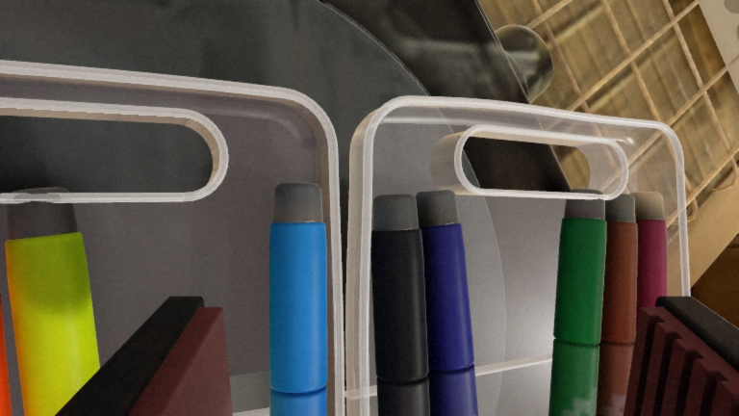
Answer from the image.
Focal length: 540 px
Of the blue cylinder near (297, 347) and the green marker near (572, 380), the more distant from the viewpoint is the green marker.
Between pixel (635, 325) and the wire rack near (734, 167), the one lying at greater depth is the wire rack near (734, 167).
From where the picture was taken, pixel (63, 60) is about 3.9 inches away.
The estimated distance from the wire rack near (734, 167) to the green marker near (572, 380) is 7.3 inches.
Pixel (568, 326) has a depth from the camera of 5.5 inches.
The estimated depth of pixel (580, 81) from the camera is 9.5 inches.
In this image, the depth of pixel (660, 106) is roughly 10.4 inches.
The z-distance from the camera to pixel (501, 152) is 6.3 inches.
